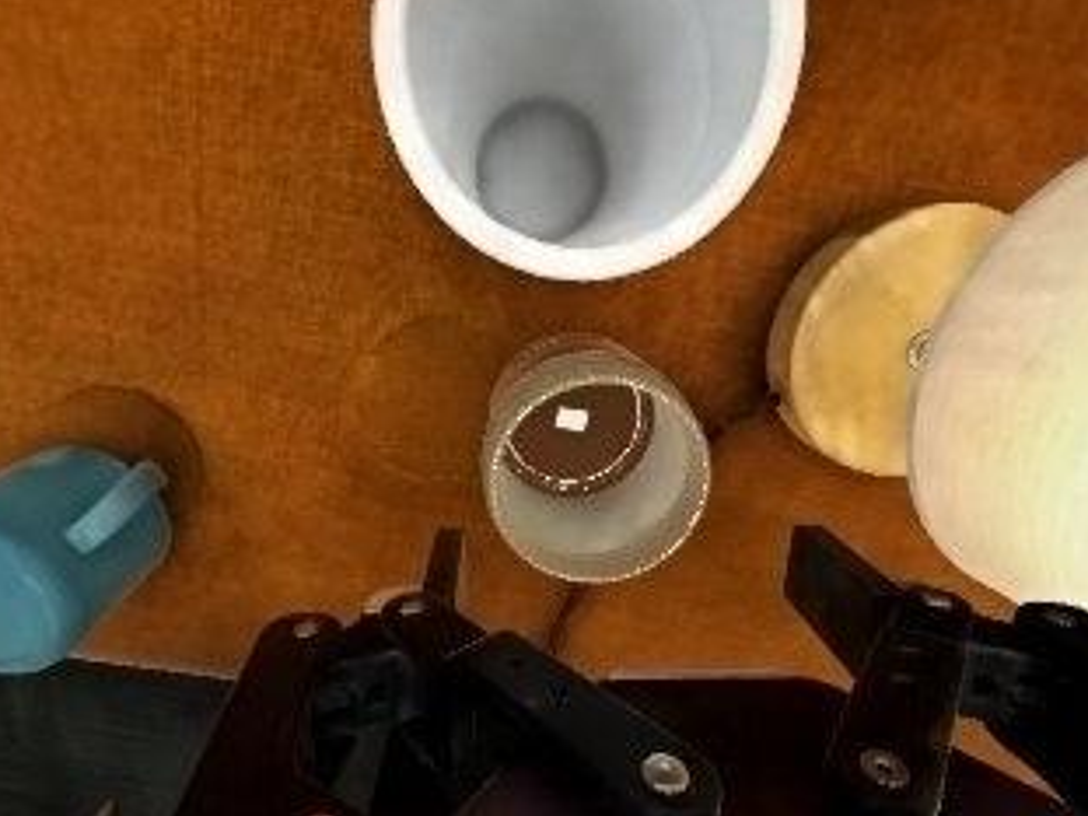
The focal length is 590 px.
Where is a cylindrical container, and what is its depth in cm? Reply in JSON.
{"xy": [610, 422], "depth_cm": 30.2}
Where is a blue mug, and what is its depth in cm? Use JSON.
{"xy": [19, 558], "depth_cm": 24.3}
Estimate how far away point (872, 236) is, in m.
0.249
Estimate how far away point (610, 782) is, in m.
0.068
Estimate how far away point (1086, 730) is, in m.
0.104
